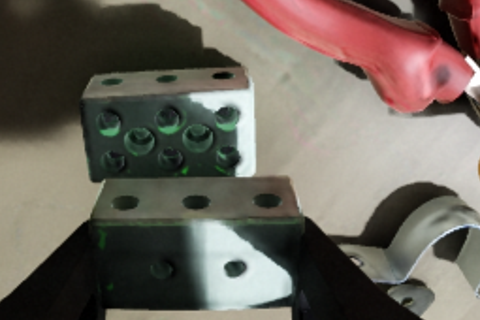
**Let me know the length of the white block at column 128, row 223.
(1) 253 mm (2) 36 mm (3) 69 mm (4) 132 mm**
(2) 36 mm

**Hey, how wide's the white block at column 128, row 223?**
25 mm

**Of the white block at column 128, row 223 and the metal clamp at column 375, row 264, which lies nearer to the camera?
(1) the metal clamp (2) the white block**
(2) the white block

